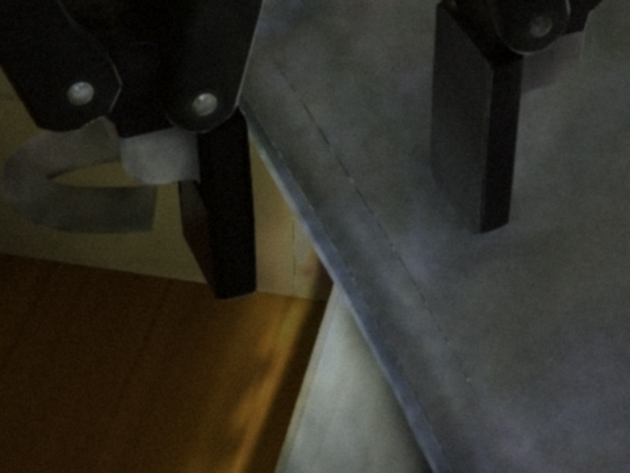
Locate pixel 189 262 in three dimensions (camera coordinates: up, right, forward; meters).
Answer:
(-0.026, -0.126, 1.628)

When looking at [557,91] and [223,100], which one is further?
[557,91]

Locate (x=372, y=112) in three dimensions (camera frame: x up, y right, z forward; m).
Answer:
(0.025, 0.011, 0.325)

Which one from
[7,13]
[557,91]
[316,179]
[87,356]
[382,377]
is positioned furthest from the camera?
[87,356]

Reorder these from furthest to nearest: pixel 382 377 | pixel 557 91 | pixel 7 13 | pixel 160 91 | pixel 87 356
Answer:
pixel 87 356, pixel 557 91, pixel 382 377, pixel 160 91, pixel 7 13

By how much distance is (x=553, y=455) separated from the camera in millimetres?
269

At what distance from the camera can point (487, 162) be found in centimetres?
27.6

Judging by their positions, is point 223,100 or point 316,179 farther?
point 316,179

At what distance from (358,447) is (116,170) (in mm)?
1313

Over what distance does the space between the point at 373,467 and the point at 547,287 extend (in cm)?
5.0

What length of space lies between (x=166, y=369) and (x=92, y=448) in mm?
115

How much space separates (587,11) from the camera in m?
0.267

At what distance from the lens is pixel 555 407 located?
27.6 centimetres

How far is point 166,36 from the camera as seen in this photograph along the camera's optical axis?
244 millimetres

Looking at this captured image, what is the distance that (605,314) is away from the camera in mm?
293

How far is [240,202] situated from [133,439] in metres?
1.258

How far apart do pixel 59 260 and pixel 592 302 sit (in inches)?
55.58

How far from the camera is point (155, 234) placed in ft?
5.294

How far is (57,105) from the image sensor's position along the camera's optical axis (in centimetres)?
23.4

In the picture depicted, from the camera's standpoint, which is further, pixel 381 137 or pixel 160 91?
pixel 381 137

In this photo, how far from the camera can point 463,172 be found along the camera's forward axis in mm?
285

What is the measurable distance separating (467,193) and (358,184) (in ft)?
0.098

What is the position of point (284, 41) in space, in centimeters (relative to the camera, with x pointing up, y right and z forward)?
(4.1, -0.6, 34.1)
